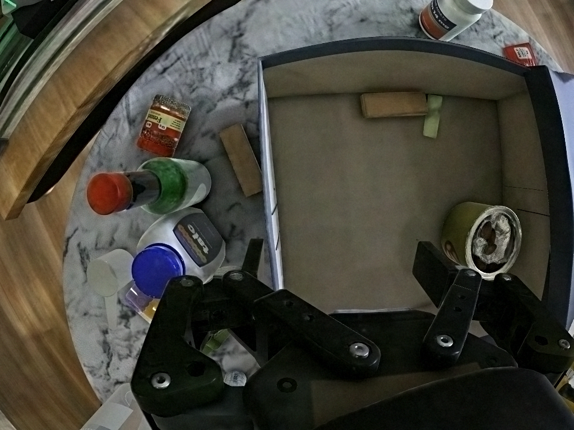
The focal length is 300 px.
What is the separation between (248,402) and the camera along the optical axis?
0.06 m

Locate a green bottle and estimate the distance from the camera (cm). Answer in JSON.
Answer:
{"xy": [184, 178], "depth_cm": 22.8}

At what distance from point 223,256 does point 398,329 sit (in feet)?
0.76

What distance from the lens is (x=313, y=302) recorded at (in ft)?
1.11

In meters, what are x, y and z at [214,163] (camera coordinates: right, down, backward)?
(-0.079, -0.057, -0.318)

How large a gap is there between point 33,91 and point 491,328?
45.5 centimetres

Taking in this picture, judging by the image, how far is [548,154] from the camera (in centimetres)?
20.9

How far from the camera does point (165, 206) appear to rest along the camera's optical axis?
21.9 cm

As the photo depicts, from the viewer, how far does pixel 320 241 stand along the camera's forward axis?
329mm

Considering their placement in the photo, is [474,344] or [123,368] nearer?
[474,344]

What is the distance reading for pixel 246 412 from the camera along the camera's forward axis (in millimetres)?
63

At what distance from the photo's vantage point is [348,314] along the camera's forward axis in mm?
94

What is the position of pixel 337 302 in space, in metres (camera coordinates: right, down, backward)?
(0.060, 0.104, -0.341)

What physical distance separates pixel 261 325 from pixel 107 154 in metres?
0.32

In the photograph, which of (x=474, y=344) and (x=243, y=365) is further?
(x=243, y=365)

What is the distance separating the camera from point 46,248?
1.08 m

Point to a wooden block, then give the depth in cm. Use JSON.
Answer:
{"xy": [406, 106], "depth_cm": 29.4}

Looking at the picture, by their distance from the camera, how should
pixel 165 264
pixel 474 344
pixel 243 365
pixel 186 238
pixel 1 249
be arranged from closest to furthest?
1. pixel 474 344
2. pixel 165 264
3. pixel 186 238
4. pixel 243 365
5. pixel 1 249

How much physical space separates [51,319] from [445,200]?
67.76 inches
